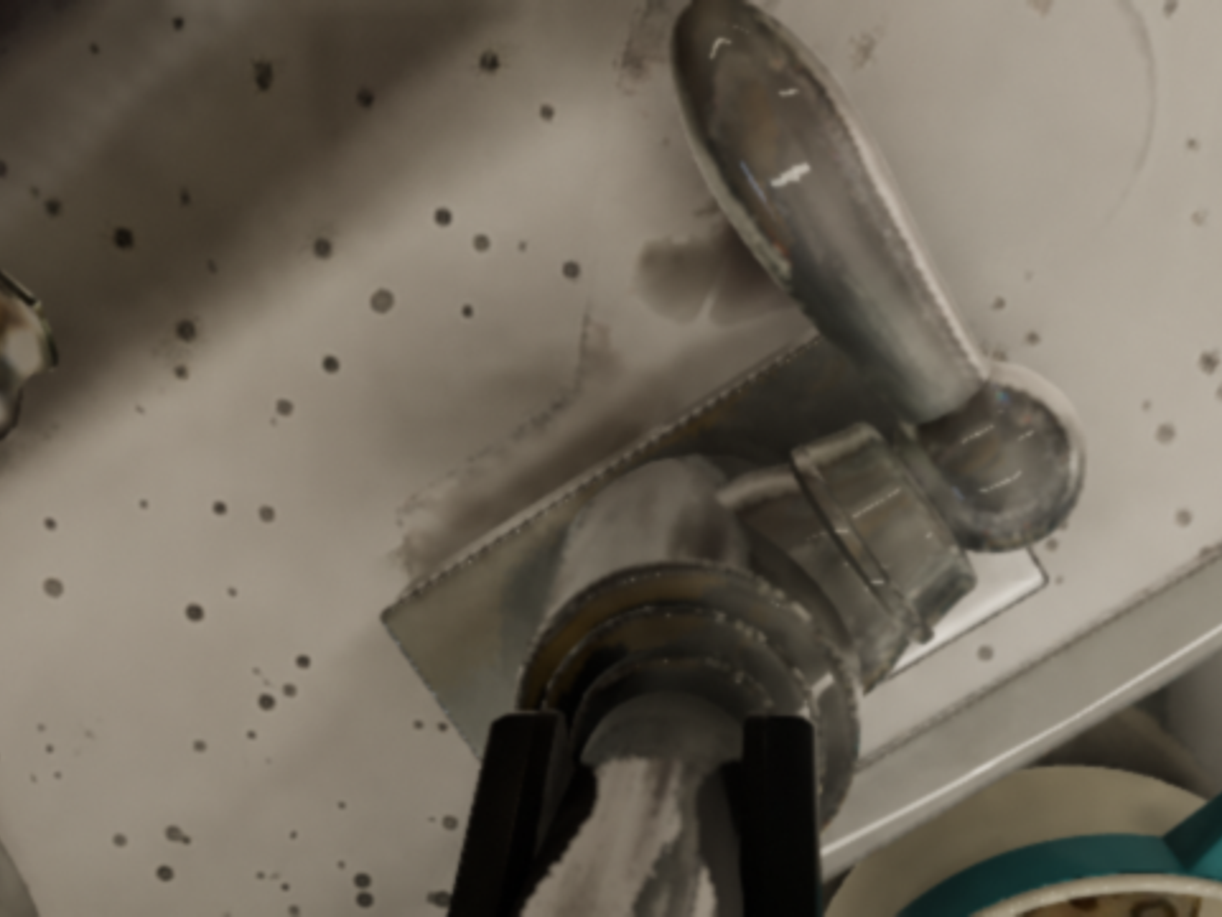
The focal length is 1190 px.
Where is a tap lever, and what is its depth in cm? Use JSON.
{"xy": [749, 115], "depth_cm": 12.7}
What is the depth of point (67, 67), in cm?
18.4
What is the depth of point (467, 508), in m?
0.196
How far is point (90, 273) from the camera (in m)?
0.189
